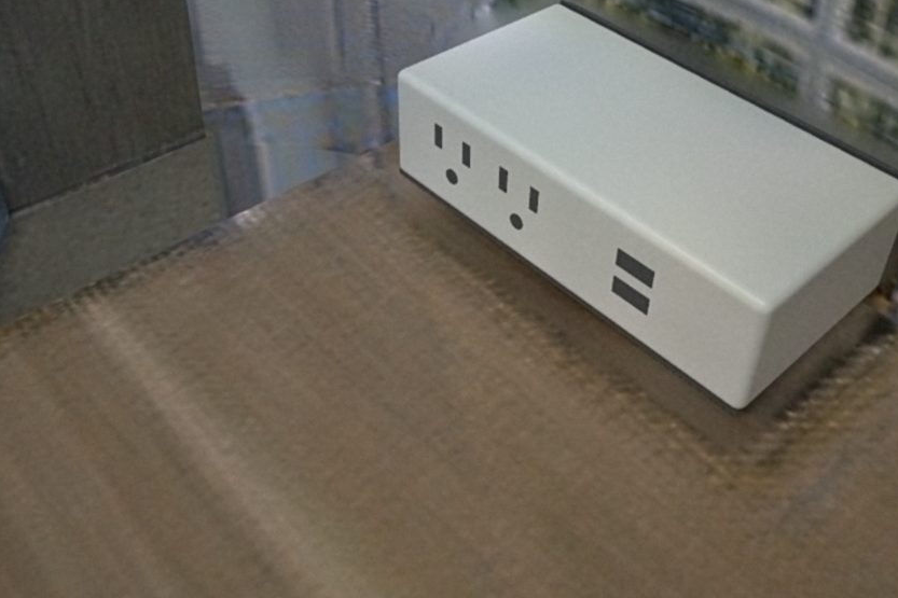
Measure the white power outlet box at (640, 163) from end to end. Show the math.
Physical span ≈ 14.4 cm
Opposite edges: (470, 41), (847, 313)
Apparent span = √((847 - 470)² + (313 - 41)²) = 465 px
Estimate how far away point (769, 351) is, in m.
0.26
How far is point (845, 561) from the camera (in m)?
0.24
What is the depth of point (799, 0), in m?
0.30
